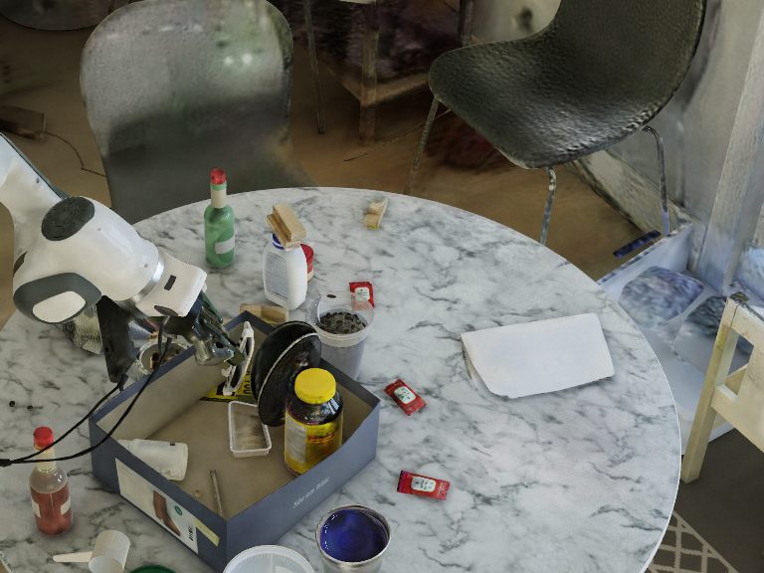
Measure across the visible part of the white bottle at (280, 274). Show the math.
Physical span ≈ 7.2 cm
Edges: (262, 274), (307, 274)
Span in the image = 307 - 262 = 45 px
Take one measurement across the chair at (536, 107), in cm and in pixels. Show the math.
Physical span ≈ 50.2 cm
Edges: (430, 90), (652, 127)
Span in the image = sqrt((652 - 430)^2 + (127 - 90)^2) = 225 px
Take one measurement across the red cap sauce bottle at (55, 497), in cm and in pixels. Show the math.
Physical span ≈ 4.9 cm
Edges: (31, 501), (69, 495)
Span in the image = sqrt((69 - 31)^2 + (501 - 495)^2) = 38 px
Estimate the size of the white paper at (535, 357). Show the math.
Physical span ≈ 22.8 cm
Edges: (465, 369), (606, 346)
Span in the image = sqrt((606 - 465)^2 + (369 - 346)^2) = 143 px
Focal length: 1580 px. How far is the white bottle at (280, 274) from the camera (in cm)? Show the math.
Depth = focal length * physical span / span in the image = 1580 * 7.2 / 45 = 252.8 cm
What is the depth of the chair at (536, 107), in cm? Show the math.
Depth = focal length * physical span / span in the image = 1580 * 50.2 / 225 = 352.5 cm
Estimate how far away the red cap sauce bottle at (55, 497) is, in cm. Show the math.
Depth = focal length * physical span / span in the image = 1580 * 4.9 / 38 = 203.7 cm
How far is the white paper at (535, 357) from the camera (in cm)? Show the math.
Depth = focal length * physical span / span in the image = 1580 * 22.8 / 143 = 251.9 cm
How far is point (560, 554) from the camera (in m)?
2.150
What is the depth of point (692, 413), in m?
3.220
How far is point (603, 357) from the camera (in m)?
2.433
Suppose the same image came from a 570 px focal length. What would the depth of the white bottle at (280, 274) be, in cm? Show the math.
Depth = focal length * physical span / span in the image = 570 * 7.2 / 45 = 91.2 cm
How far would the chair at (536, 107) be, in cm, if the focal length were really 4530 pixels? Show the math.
Depth = focal length * physical span / span in the image = 4530 * 50.2 / 225 = 1010.7 cm
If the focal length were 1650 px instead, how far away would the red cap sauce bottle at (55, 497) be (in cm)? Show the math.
Depth = focal length * physical span / span in the image = 1650 * 4.9 / 38 = 212.8 cm
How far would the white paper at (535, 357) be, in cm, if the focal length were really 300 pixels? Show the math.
Depth = focal length * physical span / span in the image = 300 * 22.8 / 143 = 47.8 cm
